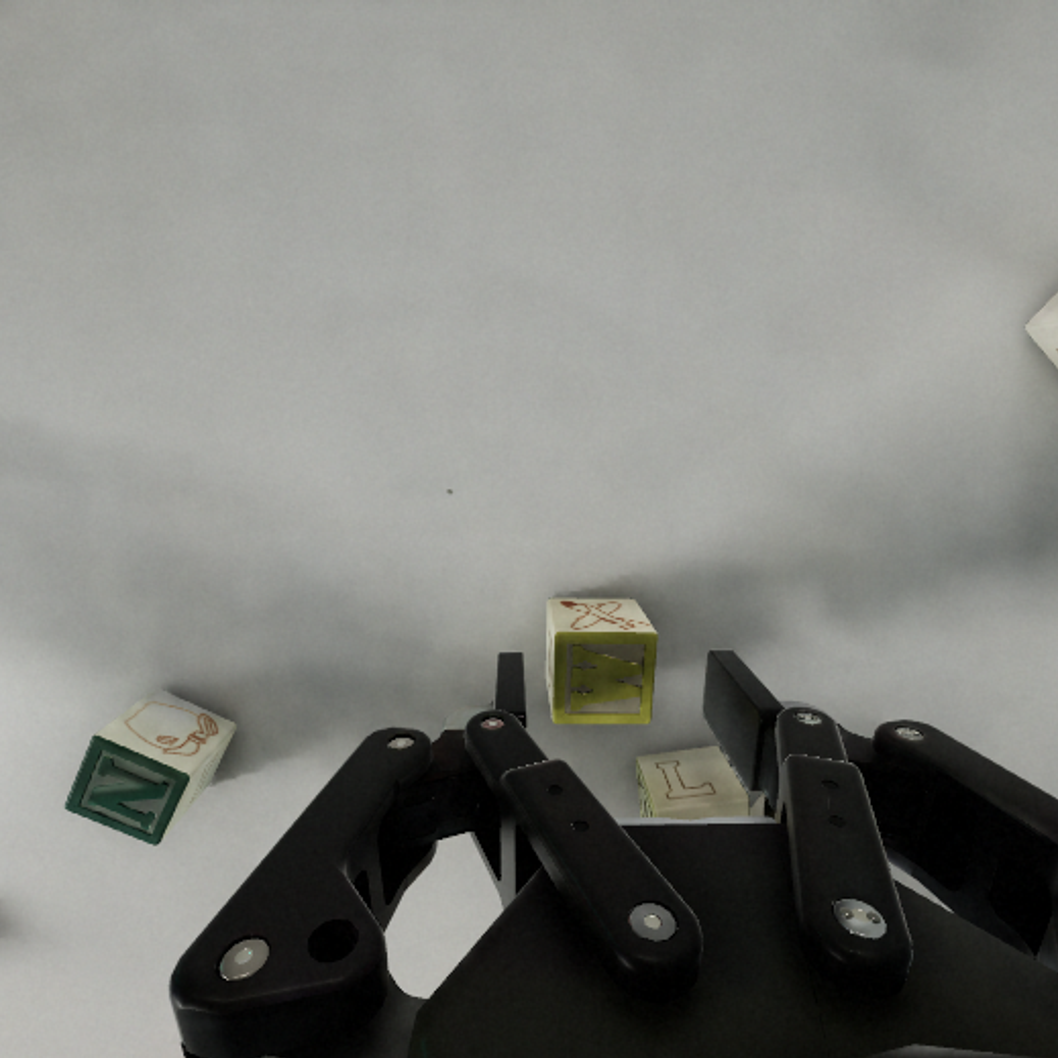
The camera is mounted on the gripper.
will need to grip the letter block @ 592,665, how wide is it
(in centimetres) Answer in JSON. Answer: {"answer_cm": 3.2}
